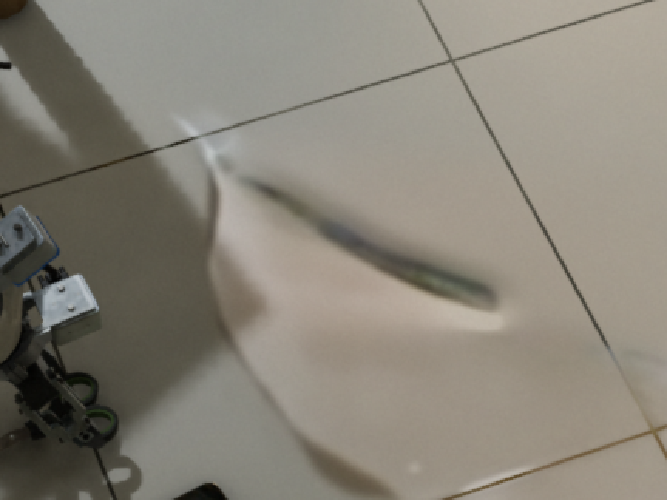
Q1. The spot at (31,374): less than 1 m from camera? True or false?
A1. False.

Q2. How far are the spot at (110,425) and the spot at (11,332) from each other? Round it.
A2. Roughly 0.2 m in a straight line.

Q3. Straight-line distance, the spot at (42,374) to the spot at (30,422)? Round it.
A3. About 0.1 m.

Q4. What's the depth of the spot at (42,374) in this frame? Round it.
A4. The depth is 2.2 m.

